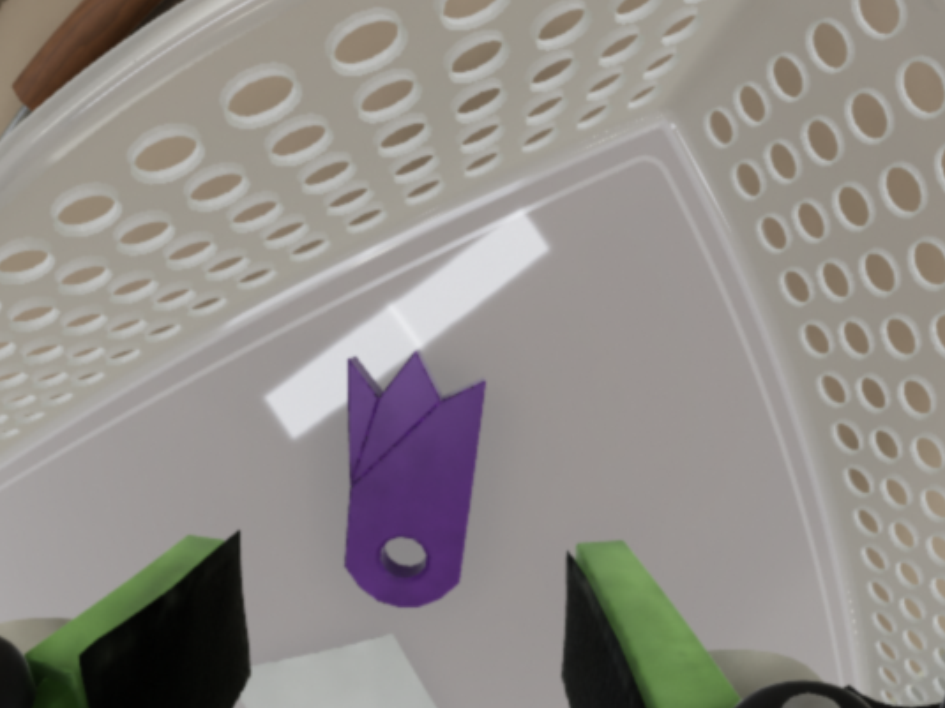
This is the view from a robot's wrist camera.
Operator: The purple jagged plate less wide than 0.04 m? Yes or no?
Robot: Yes.
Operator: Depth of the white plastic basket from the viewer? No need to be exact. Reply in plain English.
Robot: Roughly 0.11 m from the viewpoint.
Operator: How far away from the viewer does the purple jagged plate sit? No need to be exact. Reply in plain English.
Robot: 0.10 m from the camera.
